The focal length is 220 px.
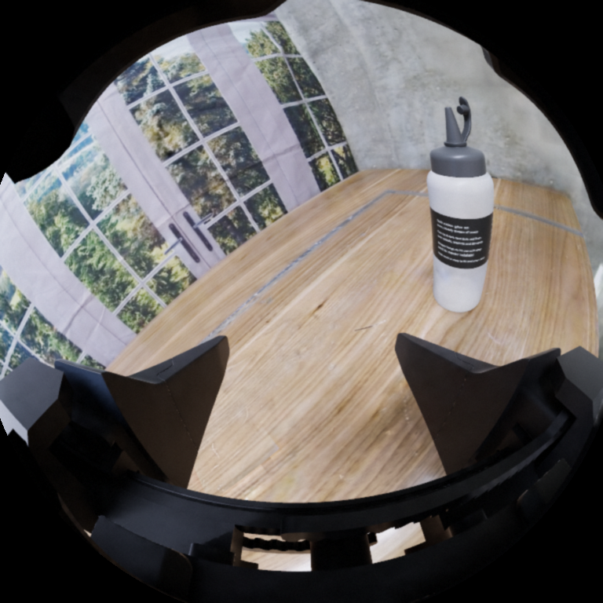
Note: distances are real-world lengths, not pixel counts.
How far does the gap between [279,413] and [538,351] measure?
0.899 feet

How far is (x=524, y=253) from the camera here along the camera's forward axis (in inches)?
7.93

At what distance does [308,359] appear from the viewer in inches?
9.53

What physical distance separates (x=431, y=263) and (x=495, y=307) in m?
0.11

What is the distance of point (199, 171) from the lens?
1.484 ft

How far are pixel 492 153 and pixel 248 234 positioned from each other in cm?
73.4

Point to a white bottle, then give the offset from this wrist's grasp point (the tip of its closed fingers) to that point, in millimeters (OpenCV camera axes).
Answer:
[458, 229], offset (119, -79, 32)

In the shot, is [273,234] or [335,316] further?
[273,234]

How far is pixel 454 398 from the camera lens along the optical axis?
6.2 cm

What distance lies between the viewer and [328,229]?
0.45 meters

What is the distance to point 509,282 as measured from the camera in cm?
19.0

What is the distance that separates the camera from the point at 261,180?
562 millimetres

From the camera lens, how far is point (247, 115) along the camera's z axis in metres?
0.46

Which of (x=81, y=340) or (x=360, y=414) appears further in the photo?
(x=81, y=340)

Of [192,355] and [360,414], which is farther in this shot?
[360,414]

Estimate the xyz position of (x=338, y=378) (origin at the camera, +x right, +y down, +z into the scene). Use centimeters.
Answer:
(3.7, 7.7, 21.0)

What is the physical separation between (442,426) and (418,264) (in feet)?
0.85

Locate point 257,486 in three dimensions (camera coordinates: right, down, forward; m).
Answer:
(-0.041, 0.171, 0.153)
